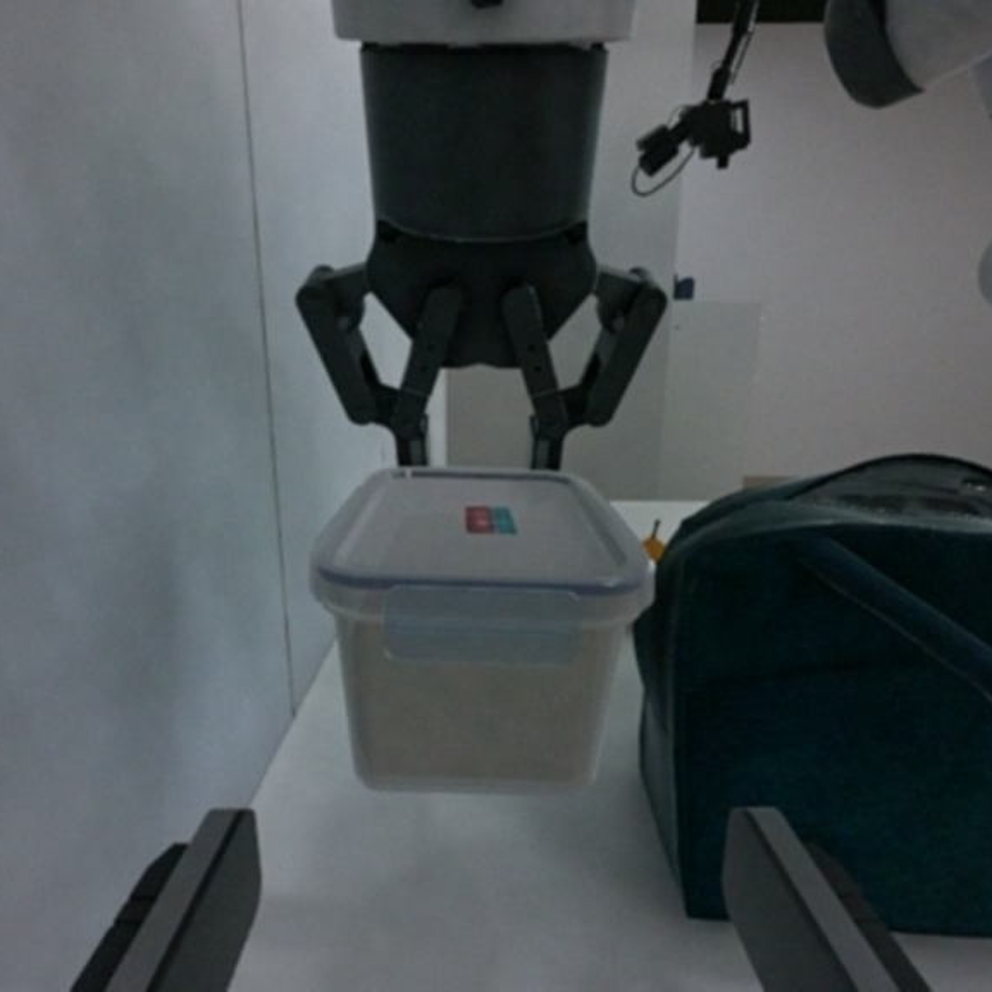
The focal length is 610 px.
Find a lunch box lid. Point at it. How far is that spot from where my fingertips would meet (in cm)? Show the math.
Where the fingertips would meet: at (491, 823), depth: about 11.6 cm
Lunch box lid: at (495, 577), depth: about 14.2 cm
Ahead = object depth - fingertip depth = 14.2 - 11.6 = 2.6 cm
Right of the fingertips: about 0.2 cm
Down from the fingertips: about -4.4 cm
Straight-line distance = sqrt(ahead^2 + right^2 + down^2) = sqrt(2.6^2 + 0.2^2 + (-4.4)^2) = 5.1 cm
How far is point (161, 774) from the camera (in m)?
0.25
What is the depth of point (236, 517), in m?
0.33
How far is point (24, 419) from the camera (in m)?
0.18
